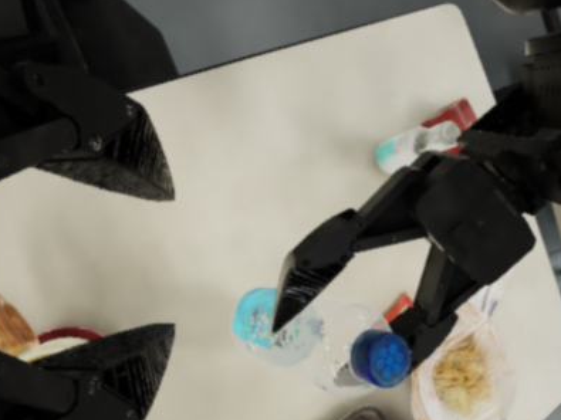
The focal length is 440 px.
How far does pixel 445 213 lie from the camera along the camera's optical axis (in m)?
0.259

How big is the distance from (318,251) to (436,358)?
0.305m

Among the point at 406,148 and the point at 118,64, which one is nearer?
the point at 406,148

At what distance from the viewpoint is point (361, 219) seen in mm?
270

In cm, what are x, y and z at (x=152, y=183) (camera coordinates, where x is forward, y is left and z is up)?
(16.9, 4.8, 0.9)

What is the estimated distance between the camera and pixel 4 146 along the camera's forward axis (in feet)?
0.335

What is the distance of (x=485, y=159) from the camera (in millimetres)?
259

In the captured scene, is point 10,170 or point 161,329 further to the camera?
point 161,329

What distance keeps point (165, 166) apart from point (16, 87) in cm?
7.8

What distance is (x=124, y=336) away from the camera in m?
0.170

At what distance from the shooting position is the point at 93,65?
0.857 m

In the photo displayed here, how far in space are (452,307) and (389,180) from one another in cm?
9.9

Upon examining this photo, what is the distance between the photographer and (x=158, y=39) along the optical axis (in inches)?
35.94

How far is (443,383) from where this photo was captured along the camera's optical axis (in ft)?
1.600

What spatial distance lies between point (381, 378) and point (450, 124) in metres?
0.302

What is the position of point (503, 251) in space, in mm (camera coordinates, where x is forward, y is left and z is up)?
(267, -140, -27)

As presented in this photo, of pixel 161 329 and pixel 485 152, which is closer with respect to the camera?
pixel 161 329

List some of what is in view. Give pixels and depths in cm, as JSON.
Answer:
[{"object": "paper food bag", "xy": [493, 388], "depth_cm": 50.1}, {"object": "clear water bottle", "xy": [307, 336], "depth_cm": 26.0}]
